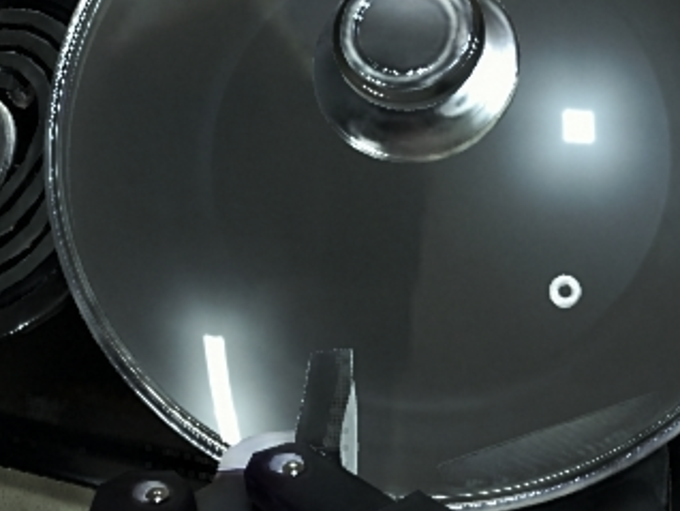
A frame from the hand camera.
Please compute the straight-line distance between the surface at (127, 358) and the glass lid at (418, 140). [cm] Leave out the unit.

11.5

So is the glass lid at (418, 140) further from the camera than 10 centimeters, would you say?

yes

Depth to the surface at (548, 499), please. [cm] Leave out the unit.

23.6

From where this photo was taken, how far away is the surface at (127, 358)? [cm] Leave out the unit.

26.7

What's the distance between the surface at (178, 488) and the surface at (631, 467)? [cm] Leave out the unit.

17.0

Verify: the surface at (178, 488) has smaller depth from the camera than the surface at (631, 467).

yes

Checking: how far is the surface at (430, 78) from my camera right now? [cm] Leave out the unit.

21.8

